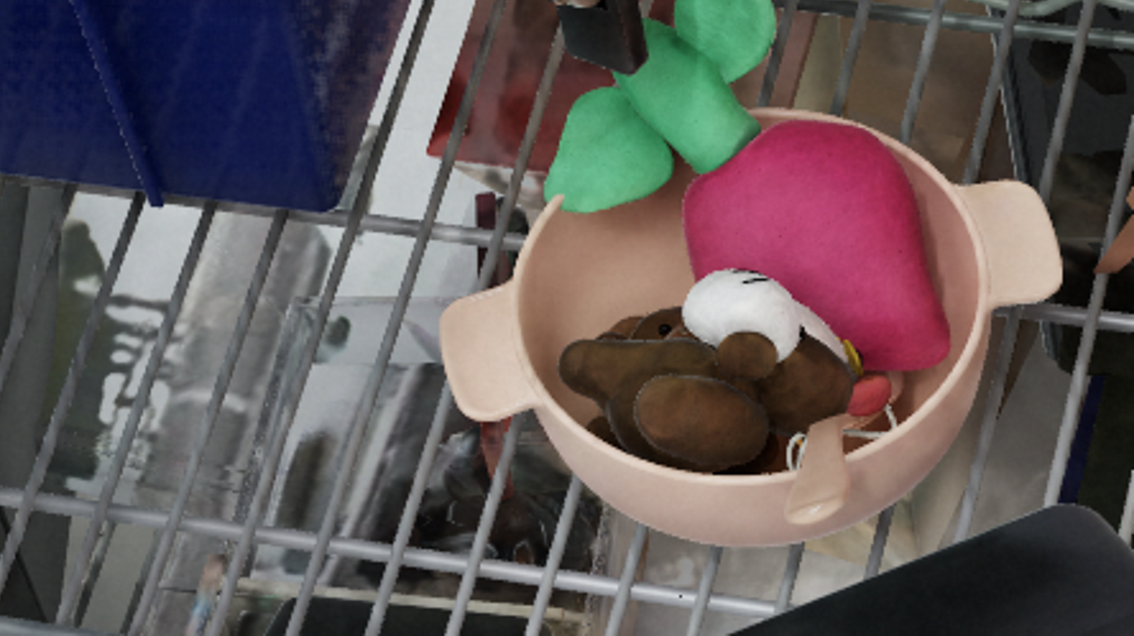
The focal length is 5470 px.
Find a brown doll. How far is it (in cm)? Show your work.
Location: (777, 392)
Endpoints: (620, 441), (835, 334)
Apparent size = √((835 - 620)² + (441 - 334)²) = 240 px
True size ≈ 6.0 cm
Depth = focal length × true size / apparent size = 5470 × 6.0 / 240 = 136.8 cm
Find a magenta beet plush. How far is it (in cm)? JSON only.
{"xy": [841, 210], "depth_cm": 136.7}
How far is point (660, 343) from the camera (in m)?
1.35
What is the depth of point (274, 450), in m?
1.42
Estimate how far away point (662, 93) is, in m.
1.39
